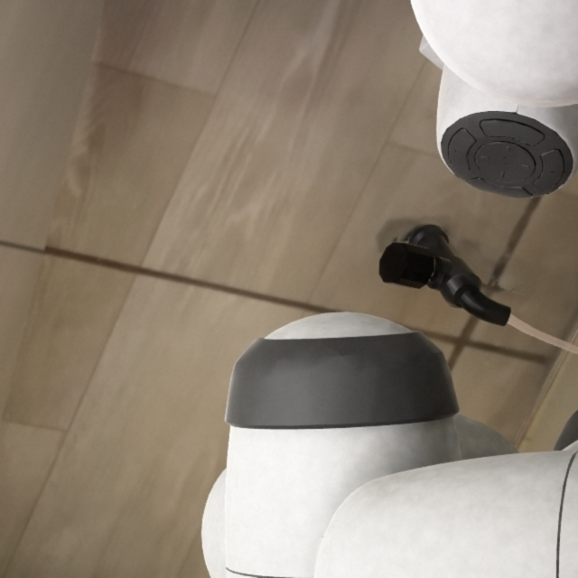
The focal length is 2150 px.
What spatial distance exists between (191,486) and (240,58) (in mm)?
341

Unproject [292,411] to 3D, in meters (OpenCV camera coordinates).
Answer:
(0.001, 0.052, 0.916)

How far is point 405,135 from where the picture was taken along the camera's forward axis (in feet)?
4.802

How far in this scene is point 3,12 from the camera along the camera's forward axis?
1.319 m

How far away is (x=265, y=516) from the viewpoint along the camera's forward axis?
3.027 feet

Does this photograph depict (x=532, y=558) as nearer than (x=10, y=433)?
Yes

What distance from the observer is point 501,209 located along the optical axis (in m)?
1.523

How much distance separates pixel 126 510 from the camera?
5.099 ft

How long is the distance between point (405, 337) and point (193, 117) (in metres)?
0.497

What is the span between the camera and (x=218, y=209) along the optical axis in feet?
4.741

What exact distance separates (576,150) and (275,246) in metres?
0.408

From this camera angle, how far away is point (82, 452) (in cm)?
151.4

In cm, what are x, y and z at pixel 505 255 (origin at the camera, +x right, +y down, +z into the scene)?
(15.5, -2.4, 154.5)

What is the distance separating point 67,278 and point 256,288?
5.40 inches

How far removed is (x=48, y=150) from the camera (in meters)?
1.379

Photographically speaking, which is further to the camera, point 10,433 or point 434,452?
point 10,433

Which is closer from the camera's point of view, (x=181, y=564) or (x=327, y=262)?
(x=327, y=262)
